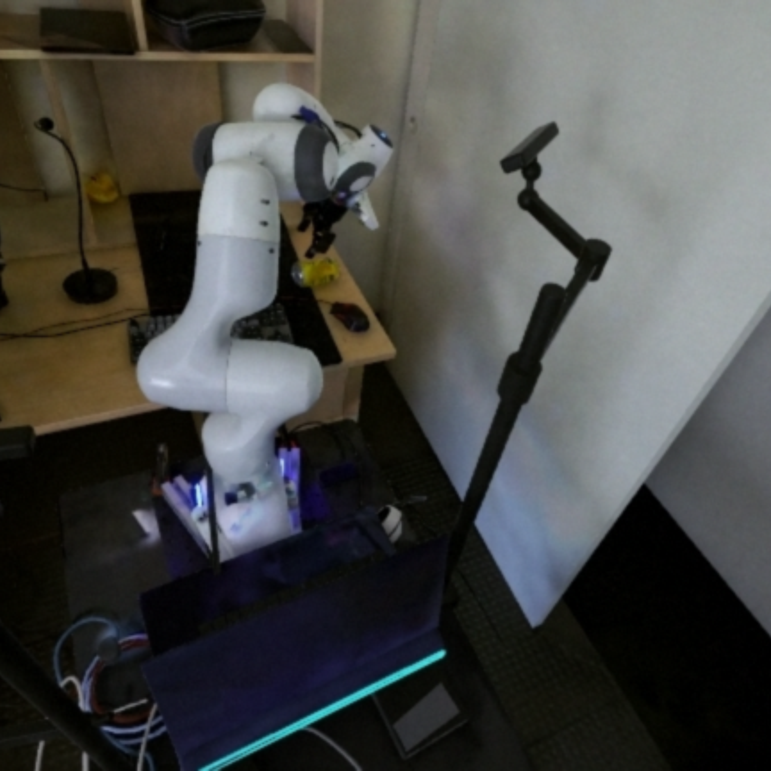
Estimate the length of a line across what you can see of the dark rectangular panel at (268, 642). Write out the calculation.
Real size ≈ 38.8 cm
Endpoints: (150, 689), (444, 574)
Apparent size = sqrt((444 - 150)^2 + (689 - 574)^2) = 316 px
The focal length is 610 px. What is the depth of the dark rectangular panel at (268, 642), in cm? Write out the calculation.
Distance from the camera = focal length * real size / apparent size = 610 * 38.8 / 316 = 74.9 cm
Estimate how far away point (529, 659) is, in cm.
182.2
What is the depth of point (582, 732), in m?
1.706
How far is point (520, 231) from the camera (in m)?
1.503
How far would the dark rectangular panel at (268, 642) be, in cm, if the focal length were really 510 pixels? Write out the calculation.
Distance from the camera = focal length * real size / apparent size = 510 * 38.8 / 316 = 62.6 cm
